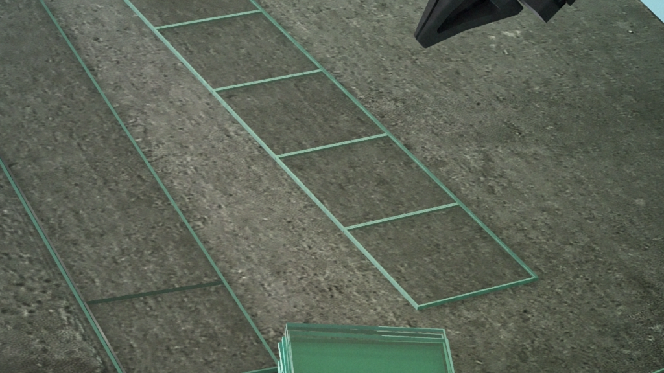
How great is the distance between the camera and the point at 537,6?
5.815 ft

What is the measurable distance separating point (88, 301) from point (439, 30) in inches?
13.98

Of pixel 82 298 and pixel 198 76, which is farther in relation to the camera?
pixel 198 76

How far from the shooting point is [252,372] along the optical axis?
1571mm

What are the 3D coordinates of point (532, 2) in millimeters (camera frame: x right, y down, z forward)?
(145, -134, 1776)

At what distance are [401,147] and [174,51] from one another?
20.9 cm

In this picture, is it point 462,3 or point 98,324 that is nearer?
point 98,324

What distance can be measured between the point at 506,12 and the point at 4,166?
15.07 inches

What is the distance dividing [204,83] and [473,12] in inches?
8.65

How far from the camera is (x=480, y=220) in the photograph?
1754 millimetres

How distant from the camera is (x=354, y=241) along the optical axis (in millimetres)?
1714

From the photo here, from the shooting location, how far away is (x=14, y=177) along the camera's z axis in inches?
68.07

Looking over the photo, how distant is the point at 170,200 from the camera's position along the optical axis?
1728 mm

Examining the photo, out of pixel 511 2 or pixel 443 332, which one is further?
pixel 511 2

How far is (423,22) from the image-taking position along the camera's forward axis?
178.2 centimetres

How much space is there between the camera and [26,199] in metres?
1.708

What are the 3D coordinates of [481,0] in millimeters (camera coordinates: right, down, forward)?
(110, -138, 1807)

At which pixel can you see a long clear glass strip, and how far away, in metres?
[127, 254], 1.665 metres
